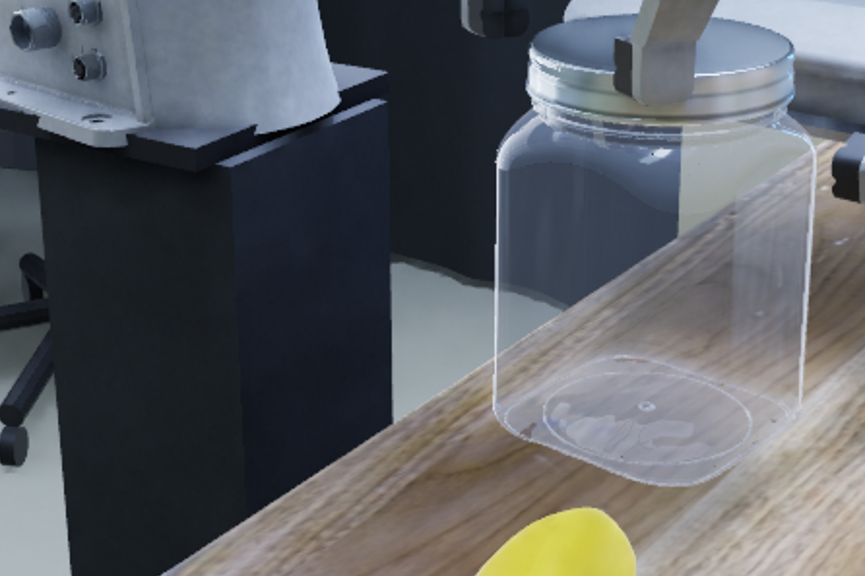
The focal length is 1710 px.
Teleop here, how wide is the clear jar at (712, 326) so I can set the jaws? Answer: The width of the clear jar at (712, 326) is 10.0 centimetres.
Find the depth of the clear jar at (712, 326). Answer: The estimated depth of the clear jar at (712, 326) from the camera is 51.4 centimetres.
